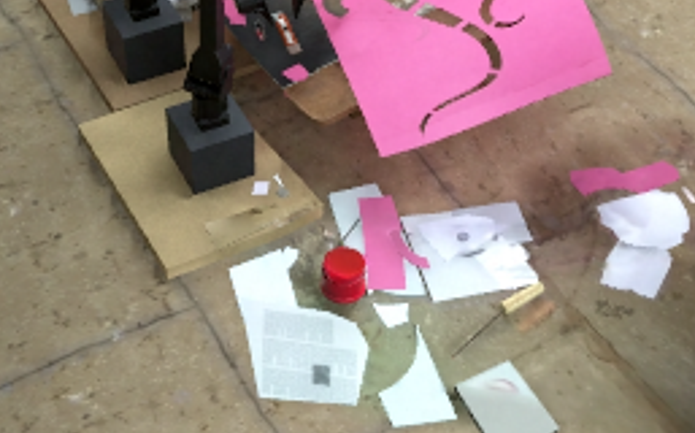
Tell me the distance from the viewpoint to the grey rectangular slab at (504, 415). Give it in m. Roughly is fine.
~2.6 metres

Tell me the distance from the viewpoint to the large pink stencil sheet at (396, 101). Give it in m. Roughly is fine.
~2.9 metres

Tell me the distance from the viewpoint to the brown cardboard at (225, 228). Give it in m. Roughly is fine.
~2.9 metres

